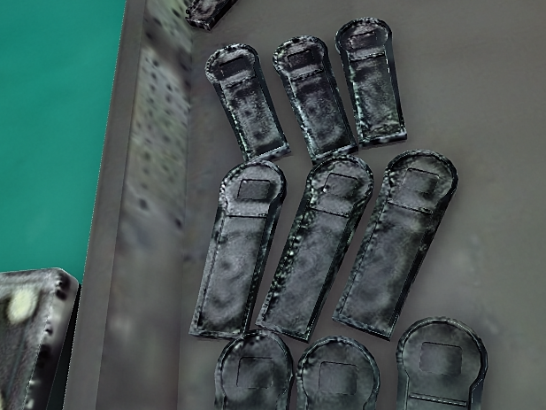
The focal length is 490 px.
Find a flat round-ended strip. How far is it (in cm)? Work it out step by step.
Pixel: (379, 78)
Endpoints: (346, 85), (396, 76)
Apparent span = sqrt((396 - 346)**2 + (85 - 76)**2) = 51 px
Actual span ~ 1.6 cm
Distance from the camera = focal length * actual span / apparent span = 490 * 1.6 / 51 = 15.4 cm
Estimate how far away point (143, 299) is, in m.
0.124
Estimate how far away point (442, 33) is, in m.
0.169
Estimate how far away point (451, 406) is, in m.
0.109
